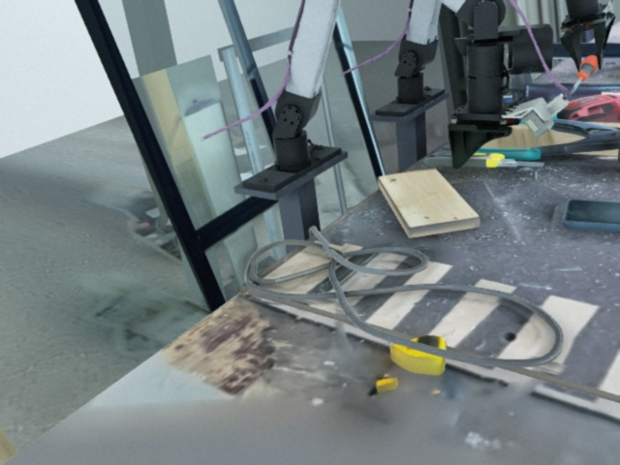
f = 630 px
In camera coordinates, the orange grey screwdriver at (590, 66) has a depth of 119.2 centimeters.
In camera coordinates, the surface at (415, 0) has a depth of 136.4 centimeters.
In camera coordinates, the black phone at (603, 221) has a depth of 85.2 centimeters.
In camera coordinates, the short wooden block at (417, 210) has a depth of 94.4 centimeters.
In camera coordinates, the surface at (444, 165) has a depth of 110.5 centimeters.
In camera coordinates, the surface at (369, 151) has a depth of 261.2 centimeters.
The surface at (259, 104) and the surface at (298, 112) differ in depth, and the closer of them is the surface at (298, 112).
